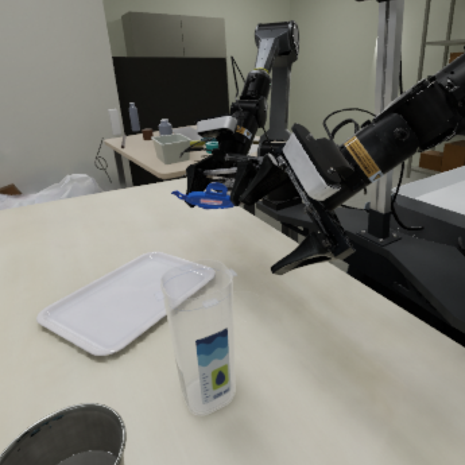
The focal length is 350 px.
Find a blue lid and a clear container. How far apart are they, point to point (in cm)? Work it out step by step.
Blue lid: pixel (209, 202), depth ≈ 60.8 cm
Clear container: pixel (183, 290), depth ≈ 41.9 cm
Offset across the image ≈ 10.2 cm
Depth offset = 60.8 − 41.9 = 18.9 cm
Straight-line distance = √(offset across the image² + depth offset²) = √(10.2² + 18.9²) = 21.5 cm
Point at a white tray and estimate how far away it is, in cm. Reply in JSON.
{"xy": [119, 299], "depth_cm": 62.0}
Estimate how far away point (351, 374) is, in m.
0.465
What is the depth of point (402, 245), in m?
0.710
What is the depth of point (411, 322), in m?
0.557
